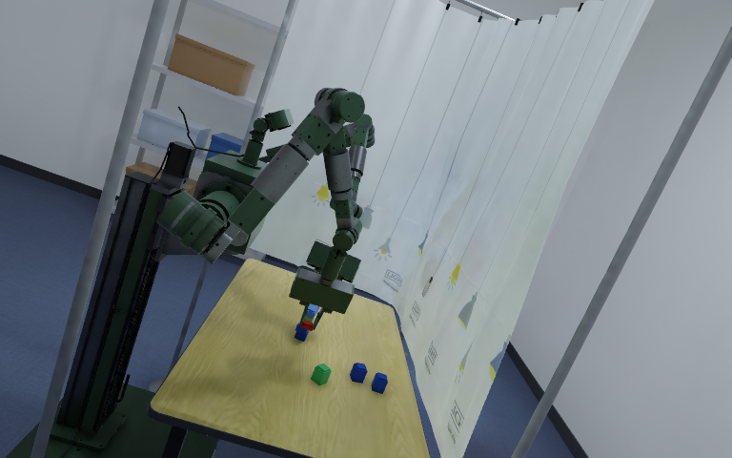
<question>I'm trying to figure out if the spot at pixel (250,310) or the spot at pixel (412,434) is closer to the camera. Which?</question>
<answer>The spot at pixel (412,434)</answer>
<question>Which of the spot at pixel (71,338) and the spot at pixel (54,433) is at the front, depth-wise?</question>
<answer>The spot at pixel (71,338)</answer>
<question>How far is the spot at pixel (185,330) located from the spot at pixel (111,413)? Use metres.</question>
<answer>0.60 meters</answer>
<question>The spot at pixel (111,413) is less than 0.8 meters from camera, true?</question>
<answer>No</answer>
<question>Can you estimate how far the spot at pixel (250,310) is from the spot at pixel (100,380)? Use metres.</question>
<answer>0.45 meters</answer>
<question>What is the Euclidean distance between the spot at pixel (71,338) and the spot at pixel (54,433)? Use metres.</question>
<answer>0.78 meters</answer>
<question>Tell me if the spot at pixel (100,380) is beyond 0.8 meters from the camera.</question>
<answer>Yes</answer>
<question>Guess how far the spot at pixel (185,330) is from the lens. Use metres.</question>
<answer>2.16 meters</answer>
